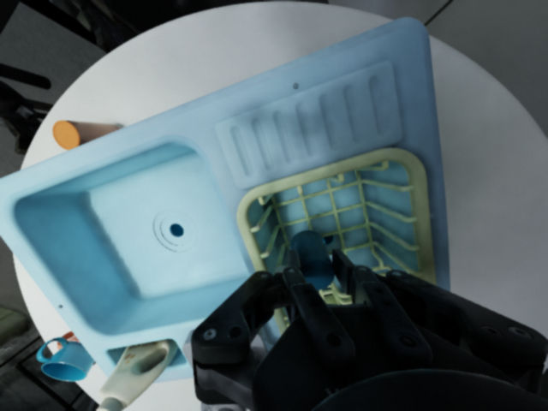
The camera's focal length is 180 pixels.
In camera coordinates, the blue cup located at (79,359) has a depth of 26.6 cm.
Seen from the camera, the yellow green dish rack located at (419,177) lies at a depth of 12.3 cm.
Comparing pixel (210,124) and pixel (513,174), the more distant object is pixel (513,174).
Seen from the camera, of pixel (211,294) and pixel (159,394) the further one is pixel (159,394).
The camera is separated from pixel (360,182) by 18.6 cm.
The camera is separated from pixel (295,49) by 19.7 cm.
